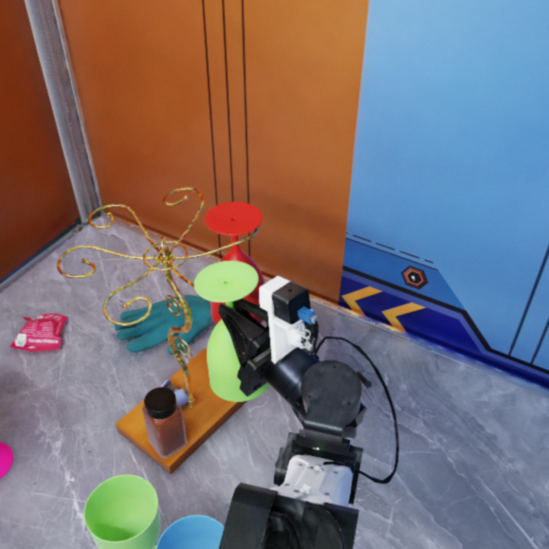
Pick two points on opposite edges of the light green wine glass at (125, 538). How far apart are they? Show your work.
True span ≈ 7.3 cm
Endpoints: (94, 542), (159, 534)
Span in pixels = √((159 - 94)² + (542 - 534)²) = 65 px
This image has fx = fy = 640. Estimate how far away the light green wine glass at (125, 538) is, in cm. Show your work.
Depth = focal length × true span / span in pixels = 640 × 7.3 / 65 = 71.9 cm
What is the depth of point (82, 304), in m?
1.207
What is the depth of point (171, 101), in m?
1.158
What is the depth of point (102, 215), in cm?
142.3
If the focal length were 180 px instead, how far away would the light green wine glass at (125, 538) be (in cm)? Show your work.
Depth = focal length × true span / span in pixels = 180 × 7.3 / 65 = 20.2 cm
